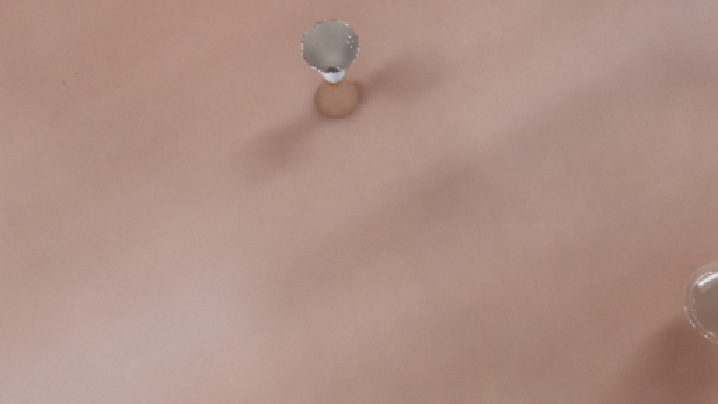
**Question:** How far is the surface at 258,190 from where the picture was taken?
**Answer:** around 69.0 centimetres

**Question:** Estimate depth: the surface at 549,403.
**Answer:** around 64.0 centimetres

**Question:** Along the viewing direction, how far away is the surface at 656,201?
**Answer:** around 68.1 centimetres

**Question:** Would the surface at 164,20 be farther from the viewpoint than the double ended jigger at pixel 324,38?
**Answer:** yes

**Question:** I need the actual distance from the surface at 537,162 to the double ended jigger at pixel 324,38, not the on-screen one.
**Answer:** around 23.5 centimetres

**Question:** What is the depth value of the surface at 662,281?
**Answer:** around 66.4 centimetres

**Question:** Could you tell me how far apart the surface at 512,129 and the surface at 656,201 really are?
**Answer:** around 14.9 centimetres

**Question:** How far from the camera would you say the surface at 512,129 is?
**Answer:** around 70.0 centimetres

